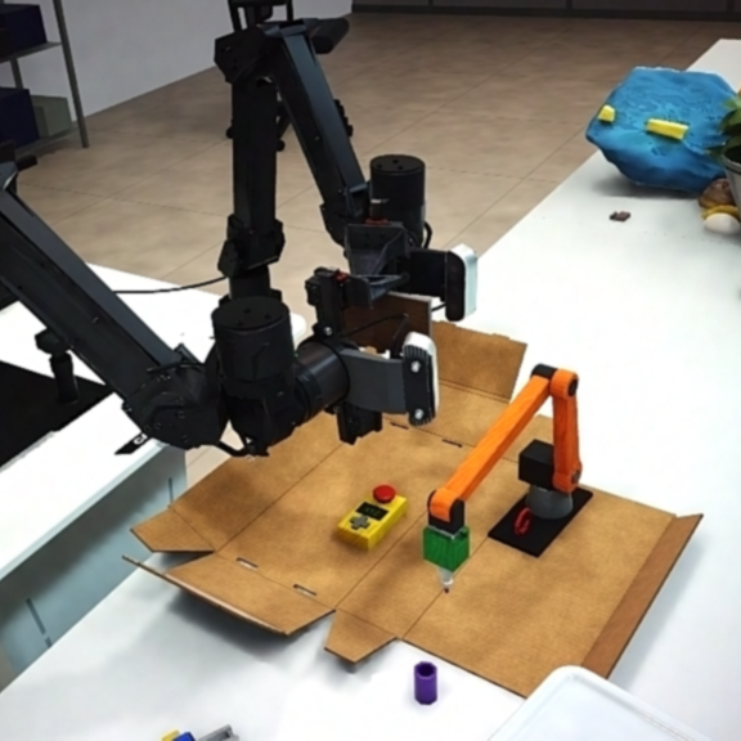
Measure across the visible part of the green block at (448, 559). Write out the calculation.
True size ≈ 3.6 cm
Edge pixels: (423, 559), (466, 559)
Apparent size = 466 − 423 = 43 px
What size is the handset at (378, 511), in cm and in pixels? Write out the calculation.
True size ≈ 6.9 cm
Edge pixels: (348, 542), (396, 495)
Apparent size = √((396 − 348)² + (542 − 495)²) = 67 px
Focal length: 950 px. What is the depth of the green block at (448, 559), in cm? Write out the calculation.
Distance = focal length × true size / apparent size = 950 × 3.6 / 43 = 79.5 cm
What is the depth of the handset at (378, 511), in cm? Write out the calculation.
Distance = focal length × true size / apparent size = 950 × 6.9 / 67 = 97.8 cm
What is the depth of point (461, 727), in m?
0.741
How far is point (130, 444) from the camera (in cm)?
113.2
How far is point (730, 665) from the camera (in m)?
0.771
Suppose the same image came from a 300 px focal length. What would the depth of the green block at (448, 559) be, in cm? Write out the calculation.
Distance = focal length × true size / apparent size = 300 × 3.6 / 43 = 25.1 cm
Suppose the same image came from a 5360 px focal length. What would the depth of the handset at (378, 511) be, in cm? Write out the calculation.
Distance = focal length × true size / apparent size = 5360 × 6.9 / 67 = 552.0 cm
